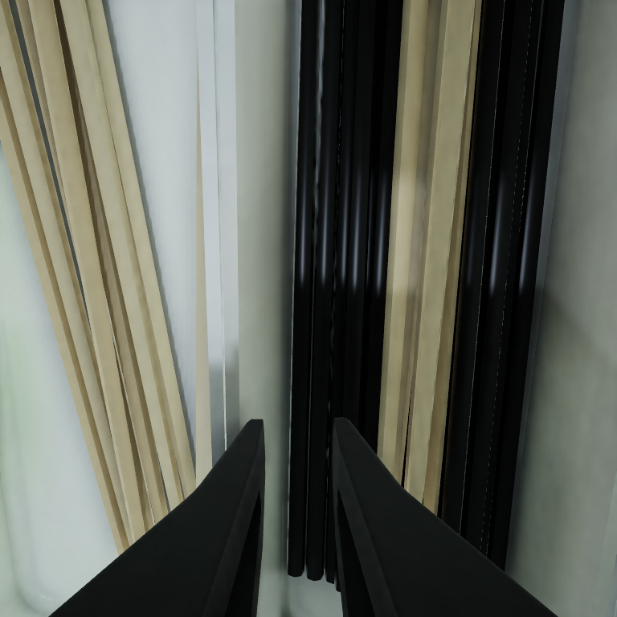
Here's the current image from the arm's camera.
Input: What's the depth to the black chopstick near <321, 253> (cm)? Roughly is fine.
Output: 15 centimeters
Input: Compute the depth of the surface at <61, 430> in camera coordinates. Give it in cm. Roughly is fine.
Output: 17 centimeters
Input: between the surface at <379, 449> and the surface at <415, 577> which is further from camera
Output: The surface at <379, 449>
